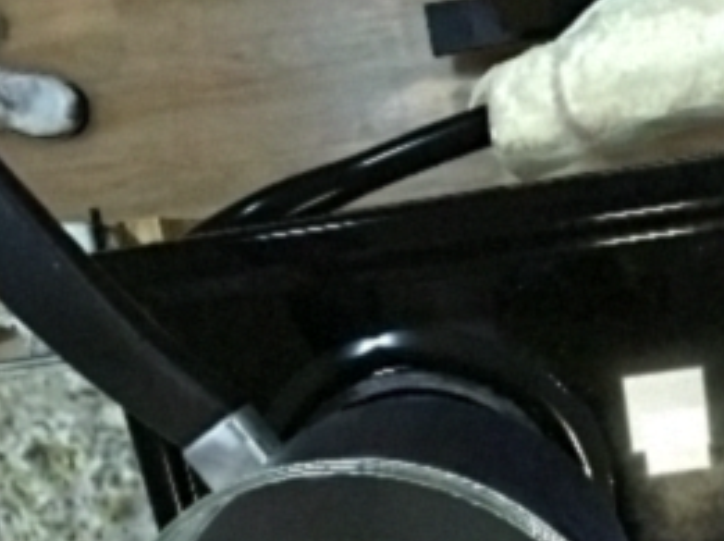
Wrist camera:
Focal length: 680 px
By what amount is the grey sneaker @ column 40, row 109 deeper than the saucepan @ column 104, row 334 in centimetres?
Answer:
113.3 cm
I want to know how far the point at column 484, row 370 is from the grey sneaker @ column 40, row 109. (Unit: centimetres)
Answer:
125.5 cm
between the point at column 700, row 181 and the point at column 328, row 464 which is further from camera
Answer:
The point at column 700, row 181
Which is the closer of the two, the point at column 545, row 137 or the point at column 153, row 117?
Answer:
The point at column 545, row 137
If you measured from the camera, would the point at column 431, row 62 or the point at column 586, row 367 be closer?
Answer:
The point at column 586, row 367
Please give distance of the point at column 153, row 117 from the saucepan @ column 104, row 334. (Unit: centimetres)
Answer:
119.6 cm
I'm wondering how far the point at column 328, row 464 is from the point at column 545, row 137. (Unit: centimetres)
Answer:
22.4 cm
